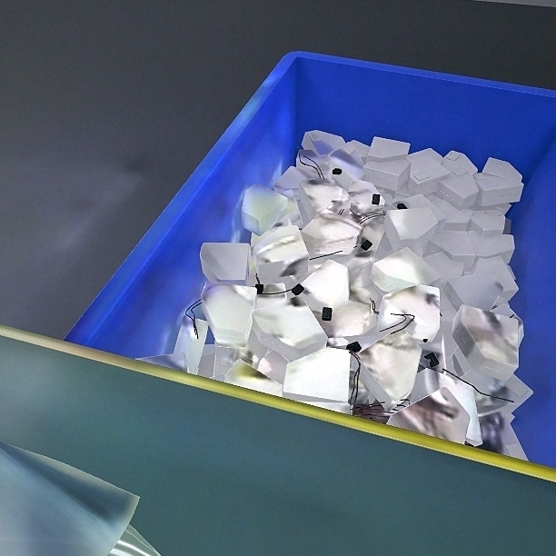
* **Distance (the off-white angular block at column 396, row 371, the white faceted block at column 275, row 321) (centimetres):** 10.5
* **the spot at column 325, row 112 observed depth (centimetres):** 61.8
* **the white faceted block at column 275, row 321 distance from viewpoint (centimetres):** 35.6
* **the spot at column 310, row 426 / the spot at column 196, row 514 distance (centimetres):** 4.7
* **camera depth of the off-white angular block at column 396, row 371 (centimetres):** 33.7
